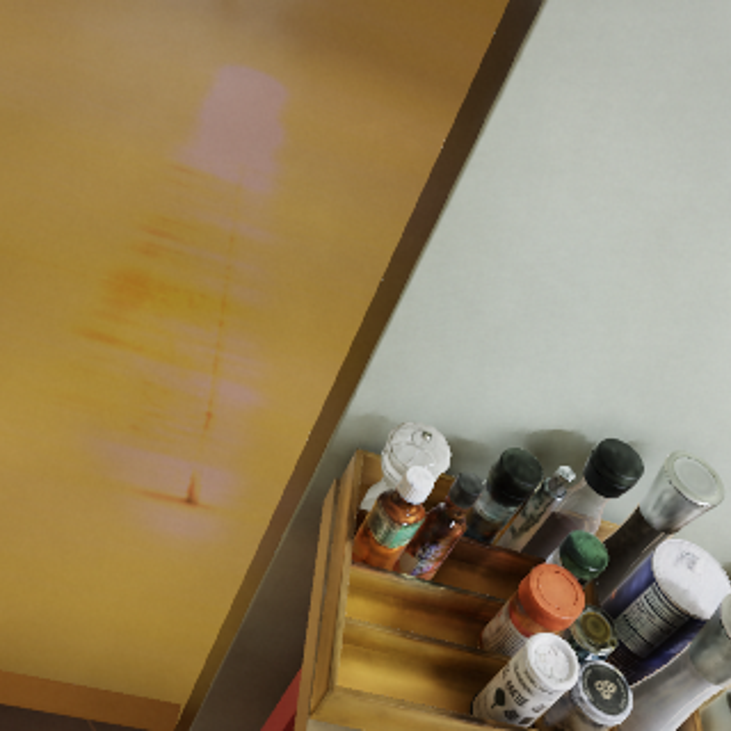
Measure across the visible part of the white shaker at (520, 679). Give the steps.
True size ≈ 4.8 cm
Endpoints: (504, 664), (548, 707)
Size in the image = sqrt((548 - 504)^2 + (707 - 664)^2) = 62 px
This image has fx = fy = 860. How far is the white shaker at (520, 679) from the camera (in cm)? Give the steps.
Distance from the camera = focal length * true size / size in the image = 860 * 4.8 / 62 = 66.6 cm
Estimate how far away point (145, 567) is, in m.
1.767
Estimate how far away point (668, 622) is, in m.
0.778
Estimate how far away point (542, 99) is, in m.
0.631
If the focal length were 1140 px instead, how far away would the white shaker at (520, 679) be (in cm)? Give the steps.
Distance from the camera = focal length * true size / size in the image = 1140 * 4.8 / 62 = 88.3 cm
